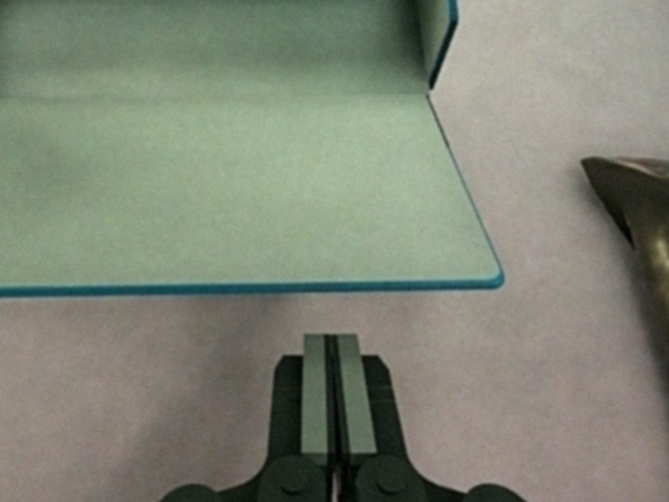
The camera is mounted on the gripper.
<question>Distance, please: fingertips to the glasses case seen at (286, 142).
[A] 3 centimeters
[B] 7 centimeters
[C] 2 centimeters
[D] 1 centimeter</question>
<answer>B</answer>
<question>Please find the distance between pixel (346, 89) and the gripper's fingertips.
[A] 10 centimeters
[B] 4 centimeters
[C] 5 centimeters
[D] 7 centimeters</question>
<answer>A</answer>
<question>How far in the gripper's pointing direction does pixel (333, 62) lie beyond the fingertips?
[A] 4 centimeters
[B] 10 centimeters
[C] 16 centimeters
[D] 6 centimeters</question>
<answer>B</answer>
